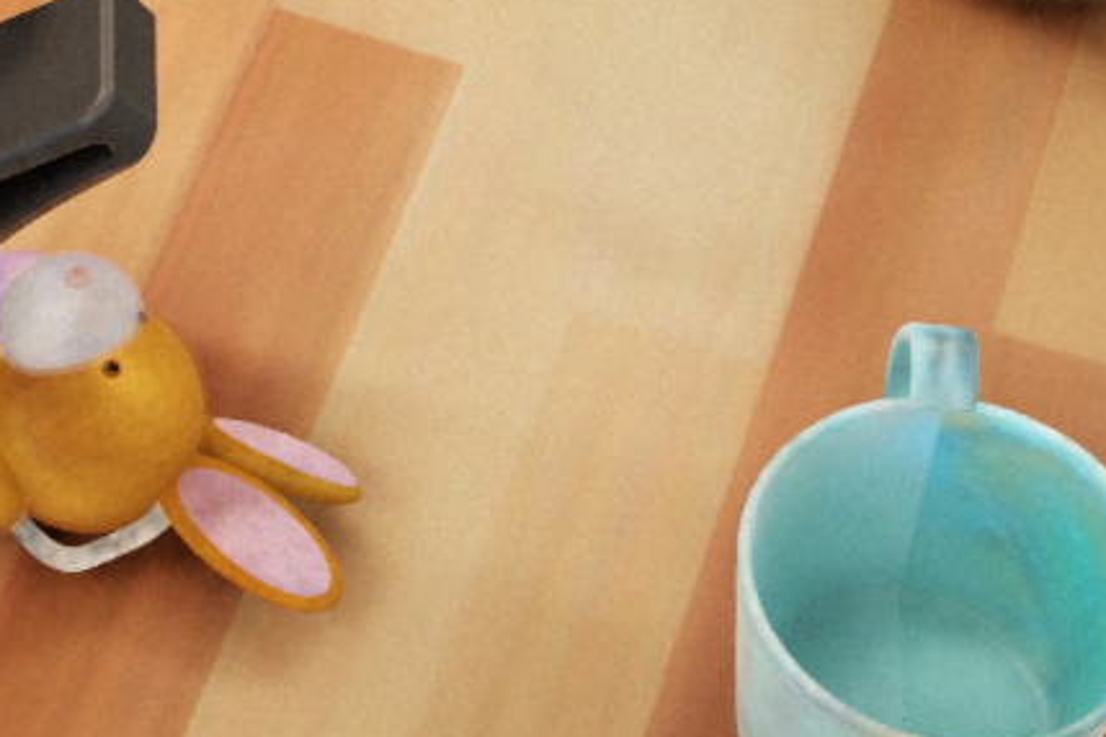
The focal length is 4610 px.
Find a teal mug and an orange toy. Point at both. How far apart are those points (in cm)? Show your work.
Teal mug: pixel (960, 704), depth ≈ 65.0 cm
Orange toy: pixel (29, 333), depth ≈ 61.7 cm
Offset in the image plane ≈ 13.5 cm
Depth offset = 65.0 − 61.7 = 3.3 cm
Distance = √(offset in the image plane² + depth offset²) = √(13.5² + 3.3²) = 13.9 cm
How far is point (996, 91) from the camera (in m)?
0.729
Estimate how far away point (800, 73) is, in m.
0.722
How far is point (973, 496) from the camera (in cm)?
64.7
